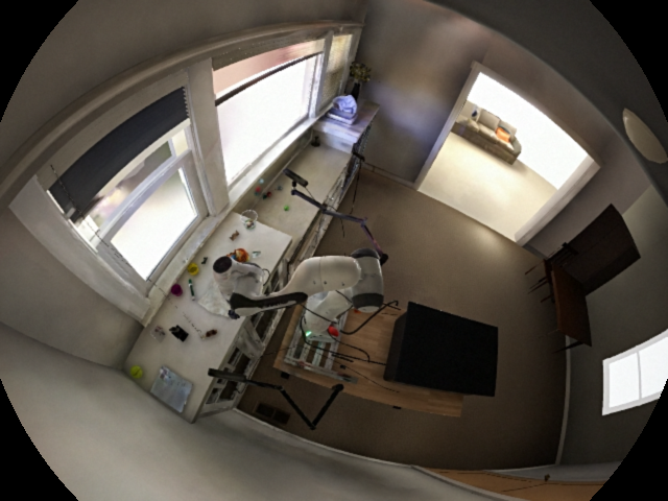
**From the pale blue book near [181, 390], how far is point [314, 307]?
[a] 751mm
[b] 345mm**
a

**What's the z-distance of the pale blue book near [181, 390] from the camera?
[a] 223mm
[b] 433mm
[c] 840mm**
c

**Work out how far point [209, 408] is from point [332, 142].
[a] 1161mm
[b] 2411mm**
b

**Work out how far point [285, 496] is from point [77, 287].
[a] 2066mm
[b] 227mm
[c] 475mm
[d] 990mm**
d

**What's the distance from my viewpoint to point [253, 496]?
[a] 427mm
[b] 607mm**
a

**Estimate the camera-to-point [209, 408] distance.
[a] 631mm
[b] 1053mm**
b

